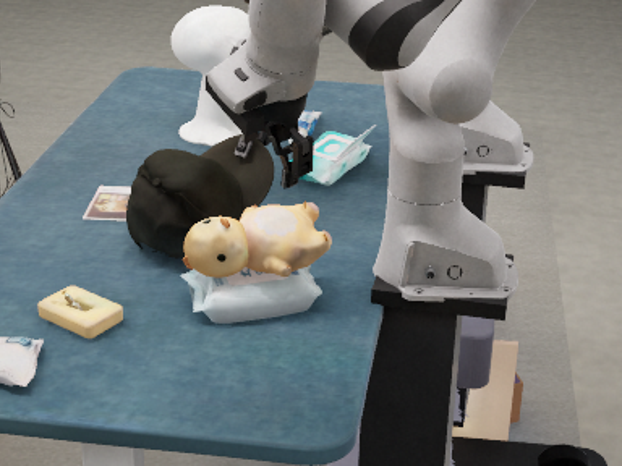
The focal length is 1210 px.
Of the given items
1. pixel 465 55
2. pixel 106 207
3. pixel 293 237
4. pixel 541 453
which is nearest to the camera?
pixel 465 55

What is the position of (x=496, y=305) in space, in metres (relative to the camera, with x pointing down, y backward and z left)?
(0.107, -1.790, -0.275)

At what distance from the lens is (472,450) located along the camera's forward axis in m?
2.675

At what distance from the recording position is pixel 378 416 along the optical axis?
6.356 ft

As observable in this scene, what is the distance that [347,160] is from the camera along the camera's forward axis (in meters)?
2.275

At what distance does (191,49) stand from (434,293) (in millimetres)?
796

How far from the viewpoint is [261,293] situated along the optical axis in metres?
1.771

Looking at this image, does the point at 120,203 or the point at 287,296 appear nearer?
the point at 287,296

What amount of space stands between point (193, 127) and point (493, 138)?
60.2 cm

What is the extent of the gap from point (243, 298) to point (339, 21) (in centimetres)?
51.1

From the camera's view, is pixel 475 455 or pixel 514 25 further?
pixel 475 455

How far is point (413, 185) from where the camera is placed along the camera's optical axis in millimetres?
1770

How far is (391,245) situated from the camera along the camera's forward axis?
1831 mm

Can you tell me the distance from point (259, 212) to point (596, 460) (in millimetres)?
1235

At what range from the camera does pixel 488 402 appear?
272.8cm

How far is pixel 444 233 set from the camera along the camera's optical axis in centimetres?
179.4

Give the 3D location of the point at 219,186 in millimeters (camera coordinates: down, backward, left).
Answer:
(-72, -1880, 142)
